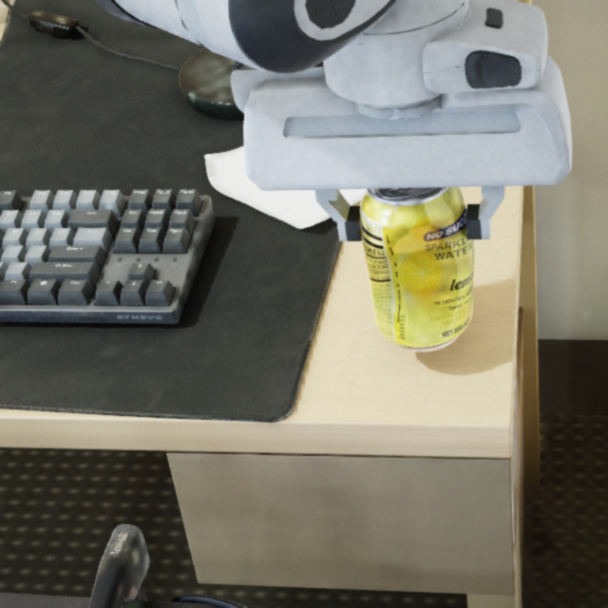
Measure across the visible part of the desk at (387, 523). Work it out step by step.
Real span ~ 23.4 cm
Endpoints: (183, 520), (513, 525)
Apparent span = sqrt((513 - 183)**2 + (525 - 520)**2) = 330 px
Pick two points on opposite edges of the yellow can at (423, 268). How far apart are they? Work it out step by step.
Real span ~ 7.1 cm
Endpoints: (366, 270), (473, 268)
Apparent span = sqrt((473 - 366)**2 + (270 - 268)**2) = 107 px
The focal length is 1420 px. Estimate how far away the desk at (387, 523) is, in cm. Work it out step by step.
Depth = focal length * real span / apparent span = 1420 * 23.4 / 330 = 100.7 cm
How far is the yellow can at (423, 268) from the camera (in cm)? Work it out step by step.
Depth = focal length * real span / apparent span = 1420 * 7.1 / 107 = 94.2 cm
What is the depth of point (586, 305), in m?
1.916
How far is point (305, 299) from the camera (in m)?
1.036
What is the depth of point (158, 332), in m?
1.028
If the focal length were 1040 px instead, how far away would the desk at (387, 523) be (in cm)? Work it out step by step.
Depth = focal length * real span / apparent span = 1040 * 23.4 / 330 = 73.7 cm
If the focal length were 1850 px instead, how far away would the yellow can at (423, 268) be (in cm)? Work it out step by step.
Depth = focal length * real span / apparent span = 1850 * 7.1 / 107 = 122.8 cm
